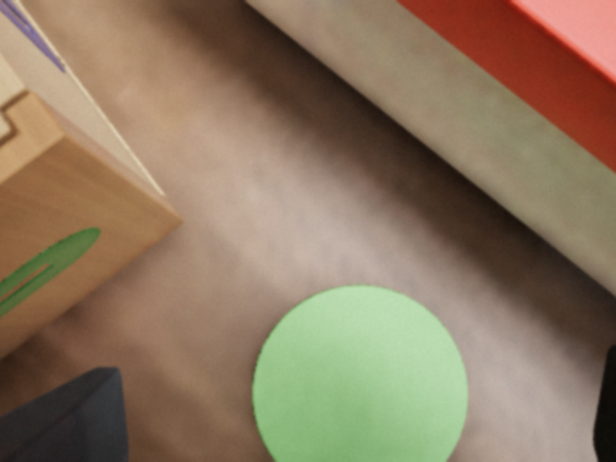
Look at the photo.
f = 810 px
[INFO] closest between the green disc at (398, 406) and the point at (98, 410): the point at (98, 410)
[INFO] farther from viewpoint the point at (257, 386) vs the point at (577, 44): the point at (257, 386)
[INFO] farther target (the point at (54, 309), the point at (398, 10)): the point at (54, 309)
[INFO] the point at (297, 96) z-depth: 17.1 centimetres
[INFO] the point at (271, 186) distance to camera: 16.9 centimetres
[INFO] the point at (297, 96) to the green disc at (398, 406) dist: 6.8 centimetres
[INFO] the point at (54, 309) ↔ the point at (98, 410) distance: 7.7 centimetres
